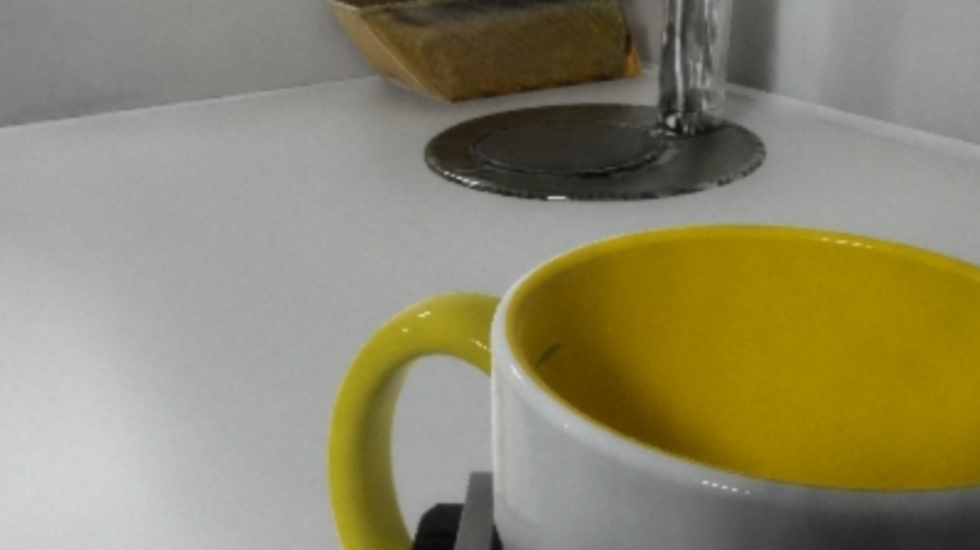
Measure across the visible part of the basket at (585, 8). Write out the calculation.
Real size ≈ 21.8 cm
Edges: (361, 52), (628, 26)
Size in pixels = √((628 − 361)² + (52 − 26)²) = 268 px
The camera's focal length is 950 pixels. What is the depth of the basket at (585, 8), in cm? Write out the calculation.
Depth = focal length × real size ÷ size in pixels = 950 × 21.8 ÷ 268 = 77.3 cm
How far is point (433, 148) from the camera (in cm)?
61.3
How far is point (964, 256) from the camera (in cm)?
44.8
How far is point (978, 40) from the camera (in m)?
0.576
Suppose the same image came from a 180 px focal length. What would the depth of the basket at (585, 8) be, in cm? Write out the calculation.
Depth = focal length × real size ÷ size in pixels = 180 × 21.8 ÷ 268 = 14.6 cm
